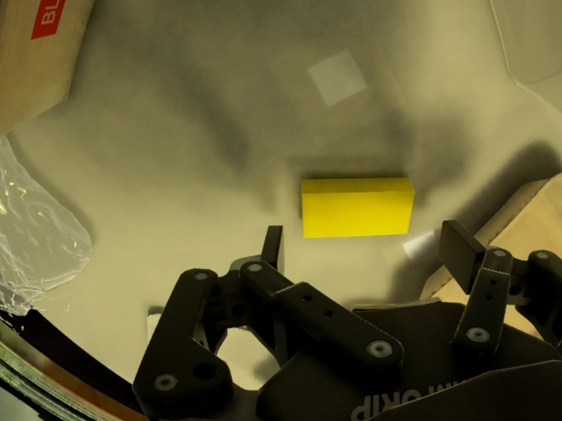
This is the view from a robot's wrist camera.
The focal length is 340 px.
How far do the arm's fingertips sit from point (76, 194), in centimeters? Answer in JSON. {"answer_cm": 17.9}
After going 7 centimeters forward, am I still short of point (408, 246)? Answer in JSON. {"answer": false}
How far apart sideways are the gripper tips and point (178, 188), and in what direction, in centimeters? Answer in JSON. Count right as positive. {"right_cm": -10.1}
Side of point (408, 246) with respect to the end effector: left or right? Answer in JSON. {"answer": "right"}
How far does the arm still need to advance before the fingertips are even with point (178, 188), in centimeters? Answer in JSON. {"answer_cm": 1.8}
